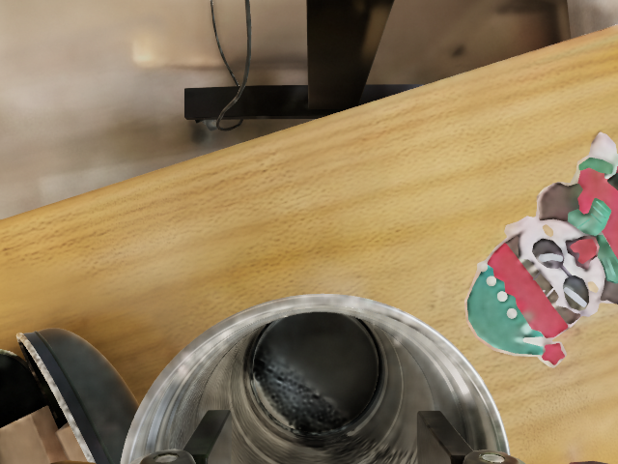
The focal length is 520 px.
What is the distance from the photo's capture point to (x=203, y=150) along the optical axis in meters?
1.22

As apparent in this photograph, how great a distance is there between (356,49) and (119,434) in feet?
2.17

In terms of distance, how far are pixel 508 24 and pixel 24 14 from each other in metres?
1.14

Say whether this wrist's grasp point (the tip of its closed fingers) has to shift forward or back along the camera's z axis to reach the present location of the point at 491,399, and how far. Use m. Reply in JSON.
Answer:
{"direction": "back", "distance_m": 0.033}

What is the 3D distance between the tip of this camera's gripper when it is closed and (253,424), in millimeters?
78

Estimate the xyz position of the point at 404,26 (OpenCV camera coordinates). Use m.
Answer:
(0.224, -0.483, 1.222)

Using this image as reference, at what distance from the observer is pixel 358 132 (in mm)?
279

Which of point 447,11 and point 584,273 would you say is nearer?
point 584,273

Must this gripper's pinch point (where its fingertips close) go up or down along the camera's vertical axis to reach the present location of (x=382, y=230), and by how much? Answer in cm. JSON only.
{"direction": "up", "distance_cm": 6.5}

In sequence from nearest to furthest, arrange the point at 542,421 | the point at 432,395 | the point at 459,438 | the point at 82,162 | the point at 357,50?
the point at 459,438, the point at 432,395, the point at 542,421, the point at 357,50, the point at 82,162

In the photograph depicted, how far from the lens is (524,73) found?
0.916 ft

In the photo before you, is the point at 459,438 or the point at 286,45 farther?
the point at 286,45

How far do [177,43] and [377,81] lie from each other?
47.9 cm

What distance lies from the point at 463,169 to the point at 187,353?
0.648 ft

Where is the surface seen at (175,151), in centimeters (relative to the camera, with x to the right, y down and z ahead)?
(-31.3, -18.9, 121.5)

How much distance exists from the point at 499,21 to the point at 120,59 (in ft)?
2.94

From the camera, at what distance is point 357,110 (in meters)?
0.28

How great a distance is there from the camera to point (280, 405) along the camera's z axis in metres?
0.24

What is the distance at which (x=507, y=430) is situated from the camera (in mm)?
273

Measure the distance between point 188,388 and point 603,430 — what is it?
0.768 feet

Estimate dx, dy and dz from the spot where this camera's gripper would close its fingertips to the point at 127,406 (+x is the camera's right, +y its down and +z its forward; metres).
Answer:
(-0.083, 0.012, 0.064)

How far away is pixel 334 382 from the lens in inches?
9.56

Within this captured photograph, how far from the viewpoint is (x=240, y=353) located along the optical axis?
0.745ft

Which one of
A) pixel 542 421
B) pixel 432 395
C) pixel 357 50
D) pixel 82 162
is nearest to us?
pixel 432 395

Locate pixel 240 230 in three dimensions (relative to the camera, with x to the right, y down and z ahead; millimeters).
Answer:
(-36, -1, 277)

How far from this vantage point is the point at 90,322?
276 mm

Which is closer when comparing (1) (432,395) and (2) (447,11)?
(1) (432,395)
